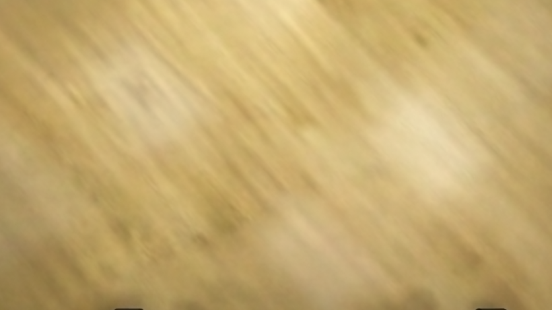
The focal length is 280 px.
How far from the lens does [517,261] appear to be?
0.09 meters

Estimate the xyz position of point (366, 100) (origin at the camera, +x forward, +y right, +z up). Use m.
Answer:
(0.095, 0.031, 0.019)

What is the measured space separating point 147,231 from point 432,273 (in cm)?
9.3

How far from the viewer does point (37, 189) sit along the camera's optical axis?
97 millimetres

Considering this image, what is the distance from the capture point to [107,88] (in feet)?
0.32

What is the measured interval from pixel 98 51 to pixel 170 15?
0.03m

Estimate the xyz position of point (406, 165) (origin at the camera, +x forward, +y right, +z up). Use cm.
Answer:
(9.3, 4.4, -0.4)

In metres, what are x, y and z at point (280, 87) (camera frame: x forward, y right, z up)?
(0.096, 0.002, 0.023)

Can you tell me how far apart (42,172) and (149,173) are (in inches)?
1.35

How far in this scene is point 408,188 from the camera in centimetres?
9.2

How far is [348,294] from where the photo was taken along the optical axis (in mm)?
91

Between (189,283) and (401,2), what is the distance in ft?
0.39

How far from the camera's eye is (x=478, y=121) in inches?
3.65

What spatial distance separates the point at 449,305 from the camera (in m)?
0.09

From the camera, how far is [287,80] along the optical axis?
0.315ft

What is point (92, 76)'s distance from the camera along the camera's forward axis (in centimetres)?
9.9
